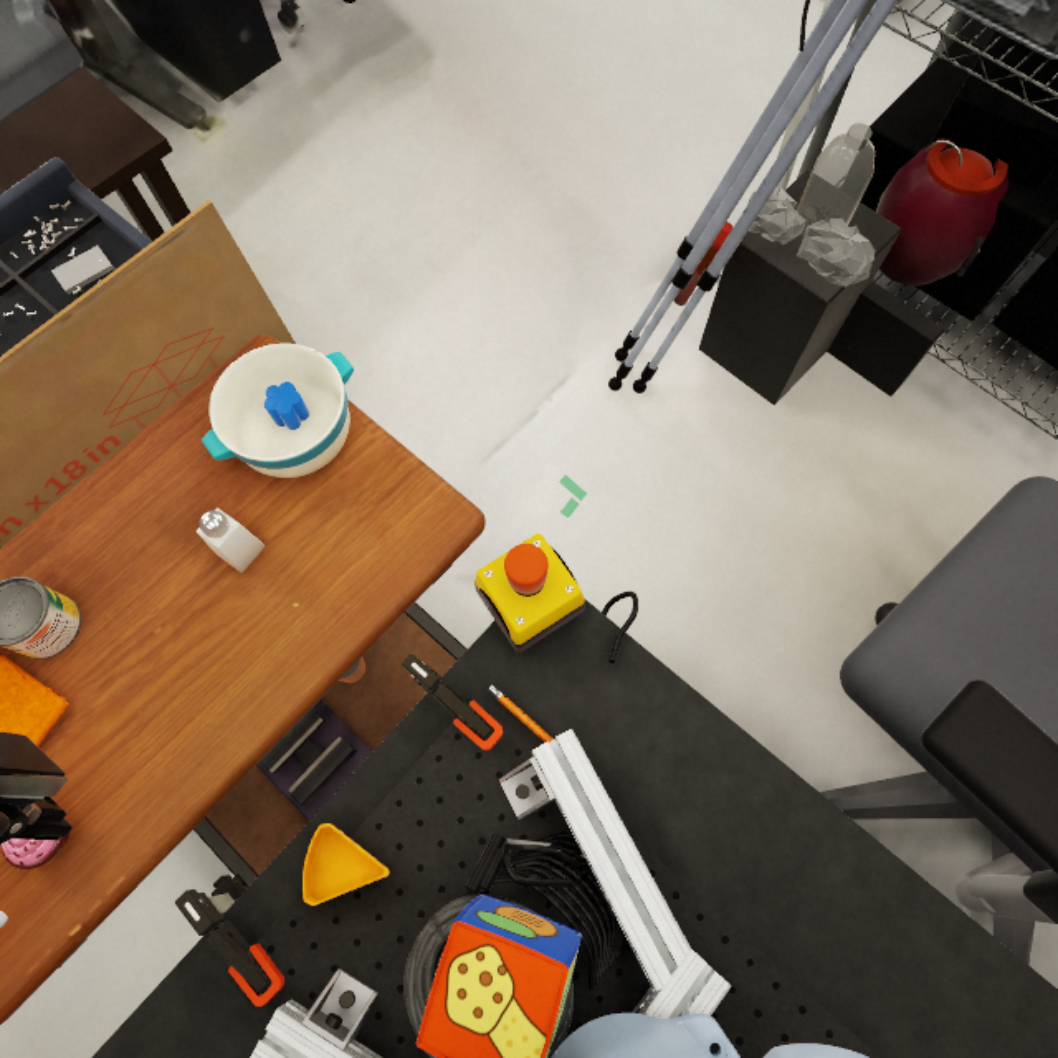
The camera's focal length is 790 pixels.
Does the yellow emergency stop box at (546, 602) measure wider than 0.061 m across?
[A] Yes
[B] No

A

Taking depth into account, what's the distance between the colourful cube at (528, 957) and the white salt shaker at (219, 524)?
[A] 0.44 m
[B] 0.95 m

A

What's the depth of the colourful cube at (528, 957) in this frame?
[A] 0.53 m
[B] 0.26 m

A

What's the distance between the yellow emergency stop box at (546, 602) and the cardboard sheet at (141, 313)?
[A] 0.19 m
[B] 0.74 m
[C] 0.47 m
[D] 0.30 m

C

What's the depth of the yellow emergency stop box at (546, 602) in this frame?
[A] 0.71 m
[B] 1.01 m
[C] 0.50 m

A

